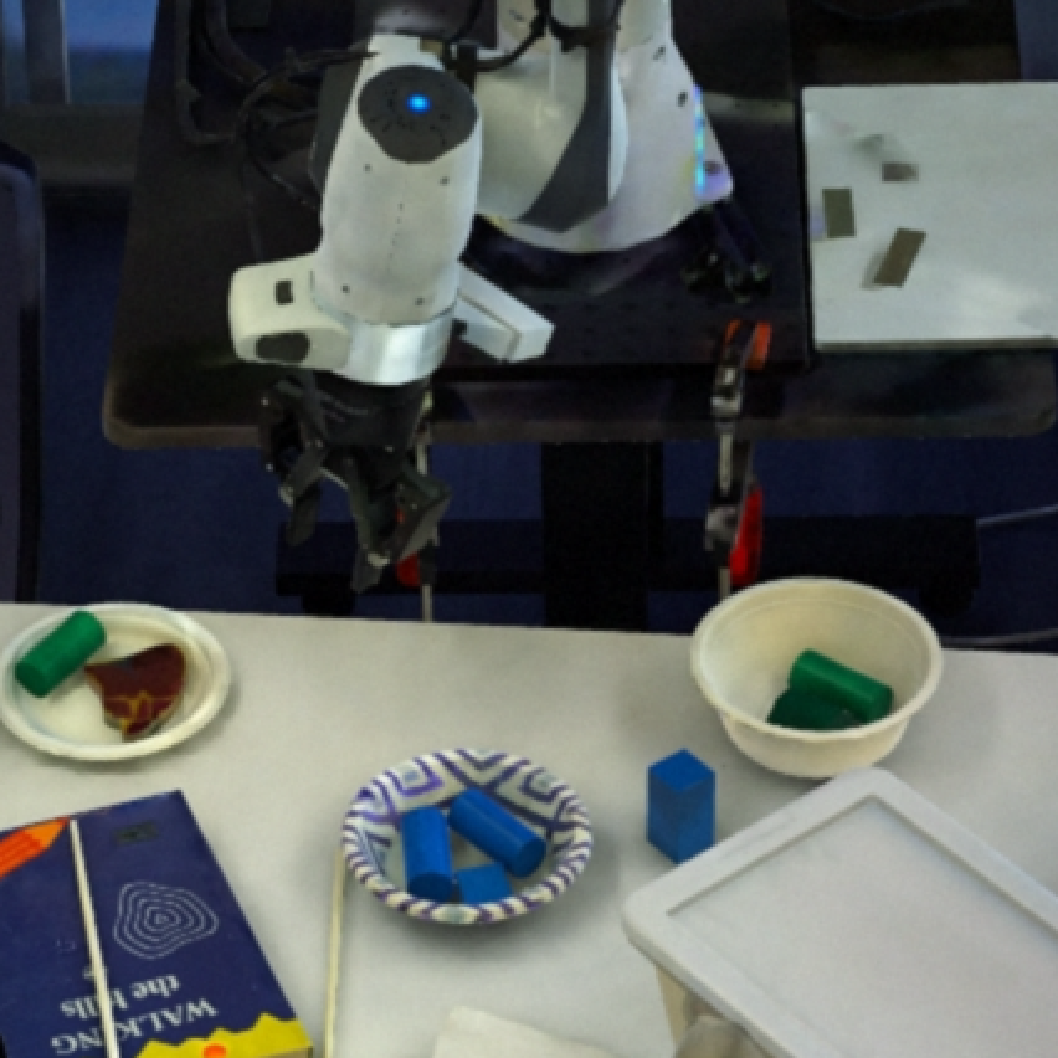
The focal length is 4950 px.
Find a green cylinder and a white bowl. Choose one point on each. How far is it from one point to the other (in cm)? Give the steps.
Green cylinder: pixel (45, 676), depth ≈ 315.0 cm
White bowl: pixel (791, 619), depth ≈ 312.4 cm
Difference in the image plane ≈ 47.2 cm
Depth difference = 315.0 − 312.4 = 2.6 cm
Distance = √(difference in the image plane² + depth difference²) = √(47.2² + 2.6²) = 47.3 cm
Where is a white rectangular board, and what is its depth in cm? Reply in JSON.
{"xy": [925, 194], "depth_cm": 326.7}
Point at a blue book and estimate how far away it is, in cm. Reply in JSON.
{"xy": [170, 1024], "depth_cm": 287.3}
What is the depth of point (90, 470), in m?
4.580
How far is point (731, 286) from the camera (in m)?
3.190
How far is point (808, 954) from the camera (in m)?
2.774
